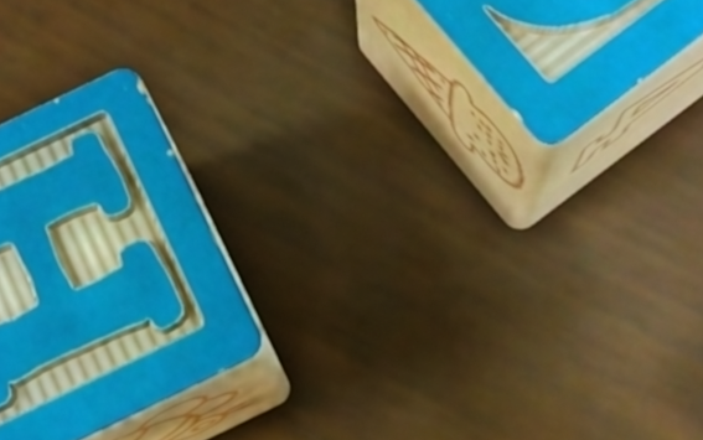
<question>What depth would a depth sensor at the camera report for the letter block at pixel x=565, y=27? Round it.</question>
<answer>5 inches</answer>
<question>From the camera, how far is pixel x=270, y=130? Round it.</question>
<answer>6 inches</answer>
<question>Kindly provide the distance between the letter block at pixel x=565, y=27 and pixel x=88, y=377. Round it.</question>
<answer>2 inches</answer>
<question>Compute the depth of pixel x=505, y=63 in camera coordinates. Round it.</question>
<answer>5 inches</answer>
